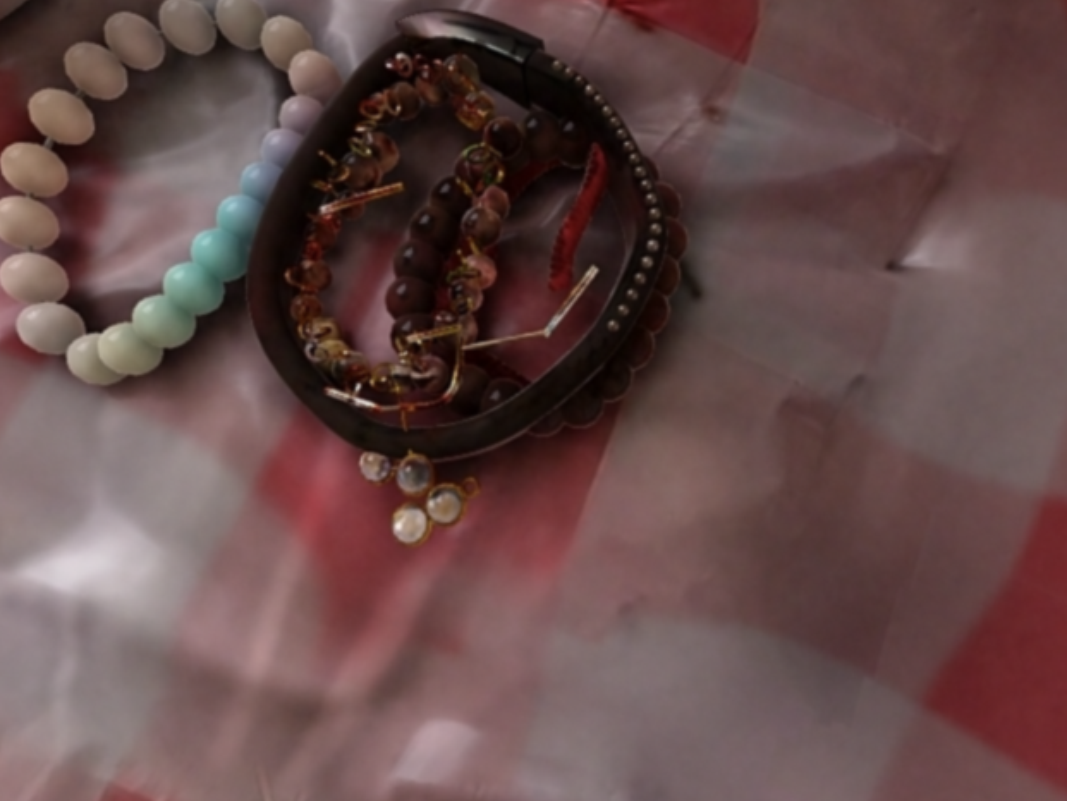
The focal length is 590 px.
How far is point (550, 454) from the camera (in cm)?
10.9
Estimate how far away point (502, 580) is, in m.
0.106
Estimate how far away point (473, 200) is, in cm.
10.3
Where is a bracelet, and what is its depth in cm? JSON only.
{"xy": [356, 169], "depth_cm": 10.6}
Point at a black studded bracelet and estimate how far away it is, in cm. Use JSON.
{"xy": [286, 207], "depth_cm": 10.3}
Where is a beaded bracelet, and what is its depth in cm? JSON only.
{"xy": [224, 253], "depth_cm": 10.2}
